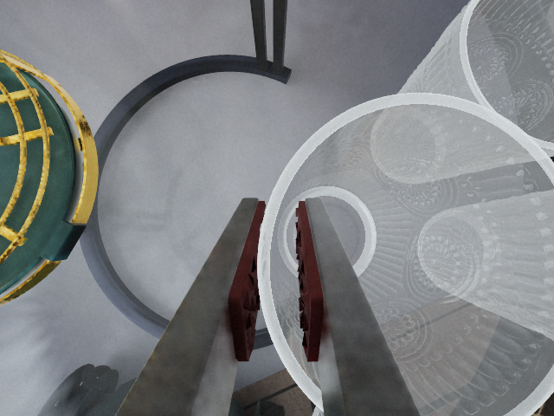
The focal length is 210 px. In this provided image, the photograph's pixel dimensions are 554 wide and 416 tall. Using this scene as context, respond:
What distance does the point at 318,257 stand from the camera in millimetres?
40

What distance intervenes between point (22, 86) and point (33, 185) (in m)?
0.077

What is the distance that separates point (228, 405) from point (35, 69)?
0.249m

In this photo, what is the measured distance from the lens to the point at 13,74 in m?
0.175

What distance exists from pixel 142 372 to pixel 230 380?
1.6 centimetres

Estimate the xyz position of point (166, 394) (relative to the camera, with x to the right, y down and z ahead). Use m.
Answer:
(-0.011, 0.019, 0.022)

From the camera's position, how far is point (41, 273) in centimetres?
15.8

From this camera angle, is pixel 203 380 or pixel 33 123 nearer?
pixel 203 380

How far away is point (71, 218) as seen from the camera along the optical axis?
0.164 m

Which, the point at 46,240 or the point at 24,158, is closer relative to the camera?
the point at 24,158

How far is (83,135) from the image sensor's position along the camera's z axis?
0.539ft

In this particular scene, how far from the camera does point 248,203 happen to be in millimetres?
66

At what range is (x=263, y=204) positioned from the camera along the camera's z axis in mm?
66

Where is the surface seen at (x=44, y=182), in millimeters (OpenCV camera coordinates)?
(-138, -15, 139)

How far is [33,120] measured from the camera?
0.173 meters

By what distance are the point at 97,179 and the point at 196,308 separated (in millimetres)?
187

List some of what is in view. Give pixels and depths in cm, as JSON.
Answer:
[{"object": "gold cup rack", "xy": [86, 141], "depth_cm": 16.5}]

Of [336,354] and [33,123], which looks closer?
[336,354]
